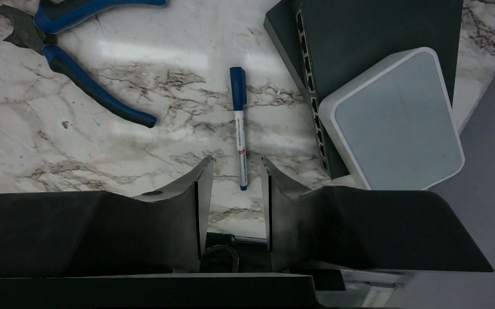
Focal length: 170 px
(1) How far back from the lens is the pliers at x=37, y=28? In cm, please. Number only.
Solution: 15.2
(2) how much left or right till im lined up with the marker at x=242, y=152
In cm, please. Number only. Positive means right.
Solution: 0.3
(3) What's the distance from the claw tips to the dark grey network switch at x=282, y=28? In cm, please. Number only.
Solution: 11.1
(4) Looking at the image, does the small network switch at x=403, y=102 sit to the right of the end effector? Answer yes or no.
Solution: Yes
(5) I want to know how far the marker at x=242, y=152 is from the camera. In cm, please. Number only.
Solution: 19.5
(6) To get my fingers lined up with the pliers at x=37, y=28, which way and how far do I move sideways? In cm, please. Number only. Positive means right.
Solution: -18.0
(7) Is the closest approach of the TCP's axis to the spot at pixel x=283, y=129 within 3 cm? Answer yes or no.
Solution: No
